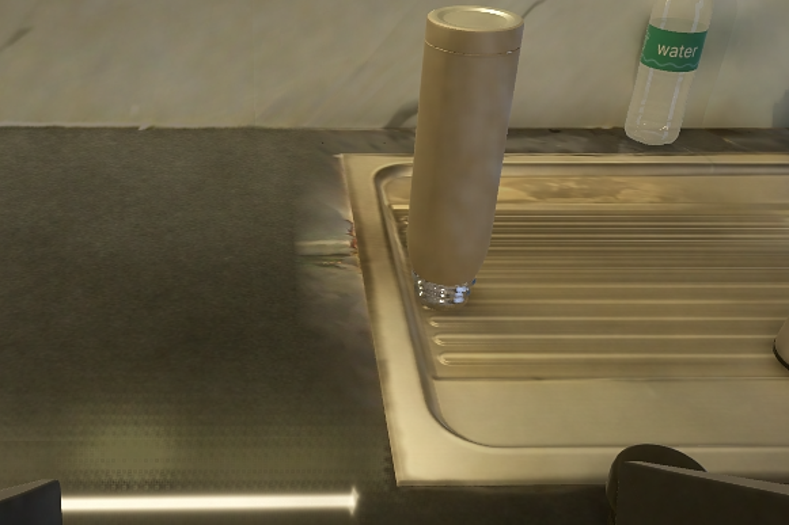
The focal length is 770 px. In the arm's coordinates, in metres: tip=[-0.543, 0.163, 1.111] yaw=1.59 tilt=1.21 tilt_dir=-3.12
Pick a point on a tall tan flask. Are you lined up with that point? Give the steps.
Tall tan flask: at (458, 84)
Going straight down, the gripper lands: below the image
Gap right in the image: about 0.107 m
Gap up in the image: about 0.415 m
Image right, in the arm's axes = (cos(yaw), sin(yaw)) = (cos(1.59), sin(1.59)) = (-0.019, 1.000)
Image up, in the arm's axes = (-sin(yaw), cos(yaw)) = (-1.000, -0.019)
Move = gap right * image right + gap up * image up = 0.107 * (-0.019, 1.000) + 0.415 * (-1.000, -0.019) = (-0.417, 0.099) m
Target = tip + move = (-0.543, 0.163) + (-0.417, 0.099) = (-0.960, 0.262) m
Distance to move = sqrt((-0.417)^2 + 0.099^2) = 0.429 m
Lined up (within 0.02 m)? 0.429 >= 0.02, so no
